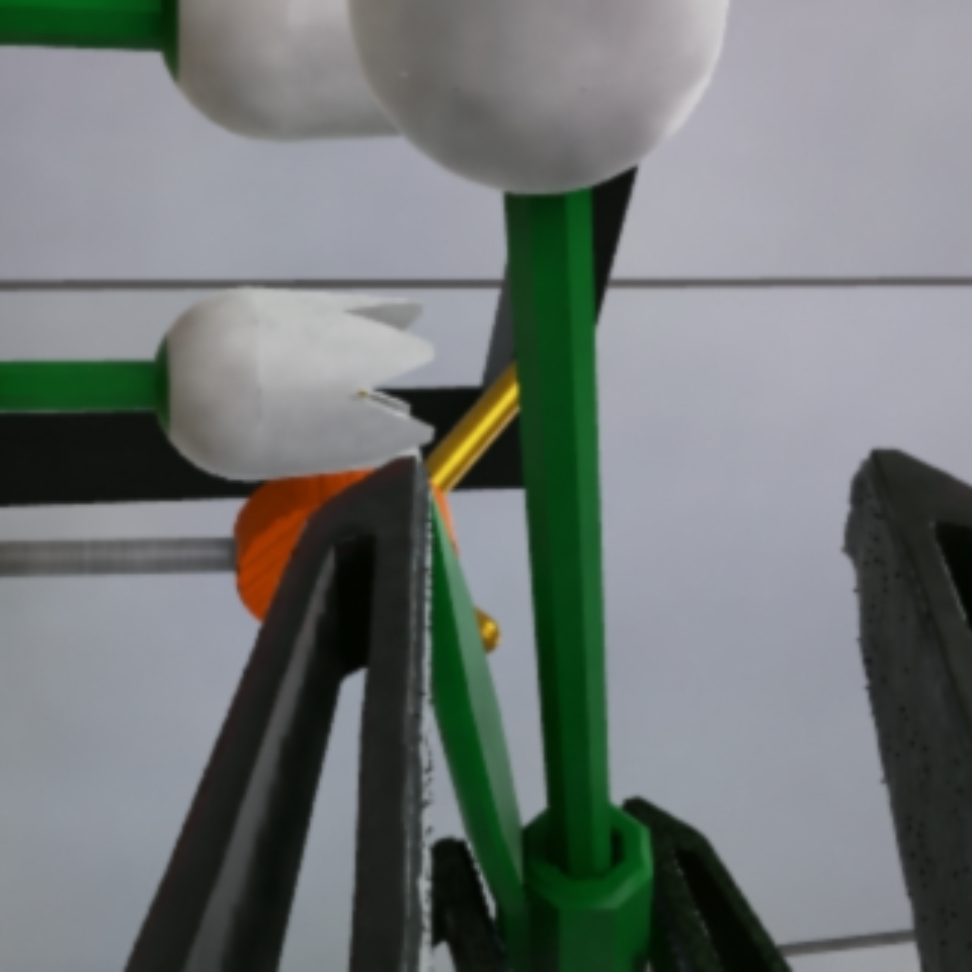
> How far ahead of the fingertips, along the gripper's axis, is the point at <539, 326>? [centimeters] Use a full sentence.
Along the gripper's pointing direction, the point at <539, 326> lies ahead of the fingertips by 2.8 centimeters.
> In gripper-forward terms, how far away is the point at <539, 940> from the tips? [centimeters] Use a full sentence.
Looking down the gripper's axis, the fingertips are behind the point at <539, 940> by 2.9 centimeters.
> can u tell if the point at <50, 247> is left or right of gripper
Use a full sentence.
Aligning the TCP with the point at <50, 247> requires a shift to the left.
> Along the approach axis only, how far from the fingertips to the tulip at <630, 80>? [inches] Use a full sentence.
The fingertips would come level with the tulip at <630, 80> after a forward move of 0.7 inches.
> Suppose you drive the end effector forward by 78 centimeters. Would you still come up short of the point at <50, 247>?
no
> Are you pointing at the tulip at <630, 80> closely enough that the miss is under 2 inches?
yes
